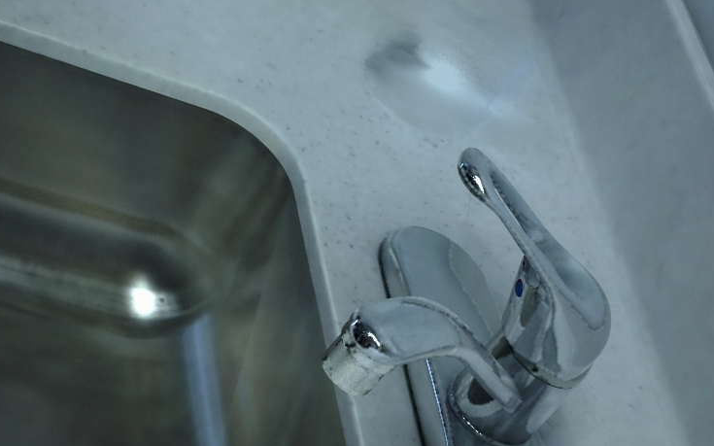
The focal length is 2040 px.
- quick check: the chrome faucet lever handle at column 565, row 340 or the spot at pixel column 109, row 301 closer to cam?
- the chrome faucet lever handle at column 565, row 340
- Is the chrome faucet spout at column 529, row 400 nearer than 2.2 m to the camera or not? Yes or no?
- yes
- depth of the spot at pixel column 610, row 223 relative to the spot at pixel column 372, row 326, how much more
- 0.429 m
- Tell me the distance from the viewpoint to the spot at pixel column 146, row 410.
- 1.061 m
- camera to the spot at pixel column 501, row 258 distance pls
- 1.060 m
